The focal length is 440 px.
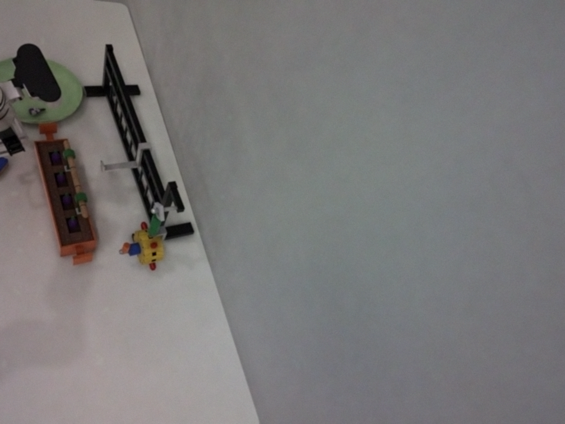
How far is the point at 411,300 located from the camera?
1.491ft

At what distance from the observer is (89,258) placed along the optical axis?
824 mm

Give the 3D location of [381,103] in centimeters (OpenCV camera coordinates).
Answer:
(10.3, -11.4, 45.8)

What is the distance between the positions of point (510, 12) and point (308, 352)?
49.7 cm

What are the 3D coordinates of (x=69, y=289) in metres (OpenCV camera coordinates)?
(-0.401, 0.146, 0.824)

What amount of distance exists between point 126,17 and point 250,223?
85.2 cm

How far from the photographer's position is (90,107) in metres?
1.050

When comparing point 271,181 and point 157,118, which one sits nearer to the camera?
point 271,181

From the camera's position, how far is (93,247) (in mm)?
869

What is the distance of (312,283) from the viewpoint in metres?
0.615

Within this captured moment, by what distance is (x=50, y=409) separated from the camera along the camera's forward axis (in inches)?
28.29

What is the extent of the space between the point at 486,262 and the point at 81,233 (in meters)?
0.738

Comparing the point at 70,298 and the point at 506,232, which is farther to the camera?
the point at 70,298

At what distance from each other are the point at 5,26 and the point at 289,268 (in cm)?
97.0

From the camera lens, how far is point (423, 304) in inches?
17.37

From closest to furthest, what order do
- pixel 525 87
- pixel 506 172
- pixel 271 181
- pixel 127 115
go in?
pixel 525 87 < pixel 506 172 < pixel 271 181 < pixel 127 115

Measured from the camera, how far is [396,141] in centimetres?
44.6

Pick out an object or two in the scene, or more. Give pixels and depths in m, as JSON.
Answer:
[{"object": "bracket", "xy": [134, 165], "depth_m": 0.915}, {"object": "railing", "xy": [96, 91], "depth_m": 1.065}]
